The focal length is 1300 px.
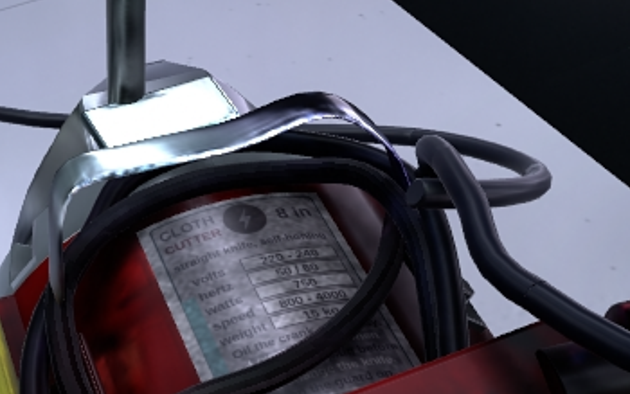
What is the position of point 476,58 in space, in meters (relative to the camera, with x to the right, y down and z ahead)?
(0.309, -0.265, 2.499)

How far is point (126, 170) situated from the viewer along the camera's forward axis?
0.303m

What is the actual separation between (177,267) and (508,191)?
85 millimetres

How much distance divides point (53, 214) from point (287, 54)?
1044 millimetres

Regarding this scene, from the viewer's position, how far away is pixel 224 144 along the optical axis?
12.25 inches

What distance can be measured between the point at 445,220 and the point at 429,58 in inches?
40.35

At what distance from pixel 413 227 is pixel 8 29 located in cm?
113.0

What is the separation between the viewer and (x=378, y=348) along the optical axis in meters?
0.305

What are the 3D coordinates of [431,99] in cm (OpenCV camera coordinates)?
(11.4, -9.5, 127.5)

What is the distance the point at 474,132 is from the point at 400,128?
82.5 centimetres

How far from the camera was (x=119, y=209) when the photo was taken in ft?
1.102

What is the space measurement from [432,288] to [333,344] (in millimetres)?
29

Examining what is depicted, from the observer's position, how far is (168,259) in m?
0.330

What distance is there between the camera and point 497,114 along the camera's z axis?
1.255 metres

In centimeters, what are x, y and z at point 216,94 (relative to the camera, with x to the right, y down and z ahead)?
(-3.1, -3.2, 41.2)

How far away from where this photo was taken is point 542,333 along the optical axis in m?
0.269

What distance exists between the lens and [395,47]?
1348mm

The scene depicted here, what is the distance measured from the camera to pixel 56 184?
0.308 meters
